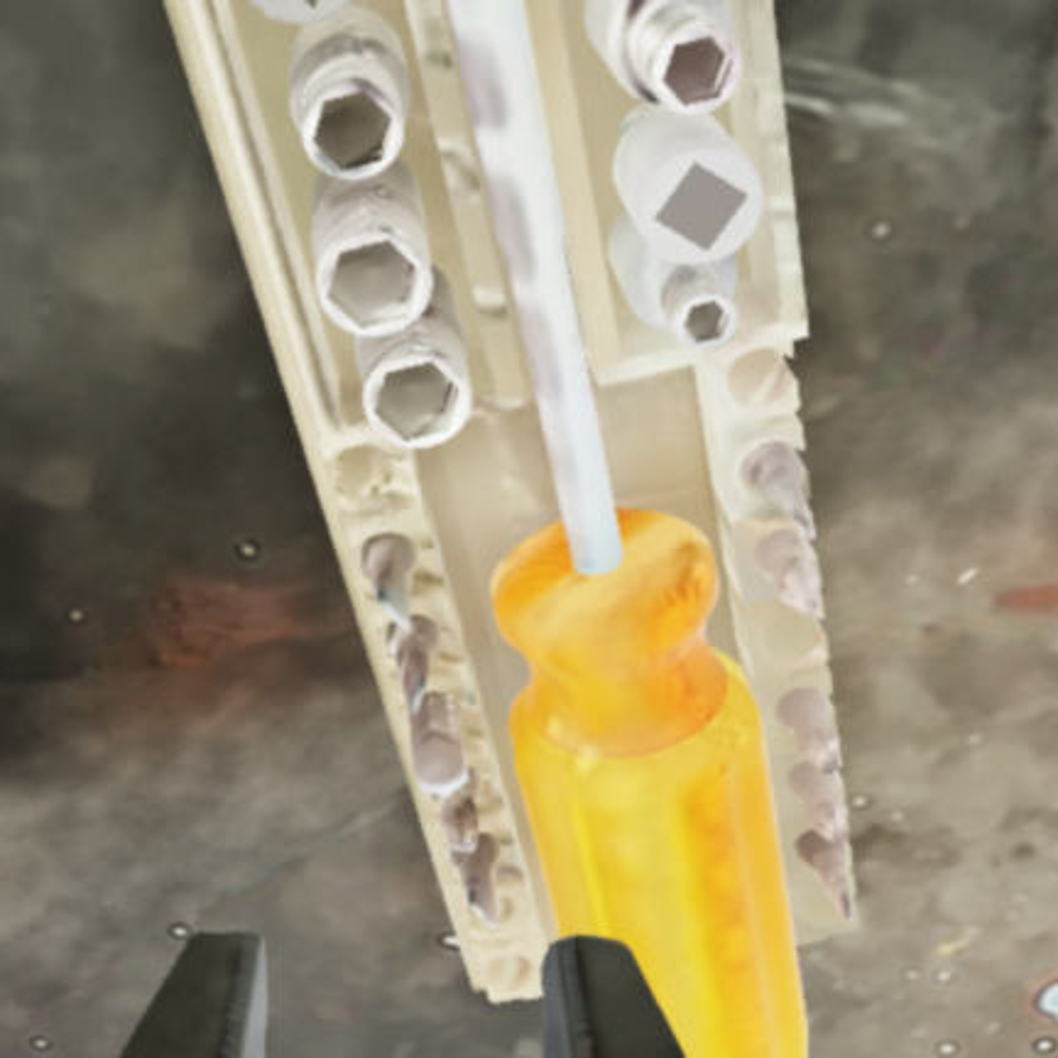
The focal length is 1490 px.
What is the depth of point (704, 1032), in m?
0.188
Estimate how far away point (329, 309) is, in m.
0.144
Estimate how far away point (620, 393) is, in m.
0.174
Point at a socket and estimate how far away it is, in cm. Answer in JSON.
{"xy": [348, 89], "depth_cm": 13.4}
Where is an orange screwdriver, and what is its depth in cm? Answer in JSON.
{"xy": [655, 767], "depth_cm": 16.7}
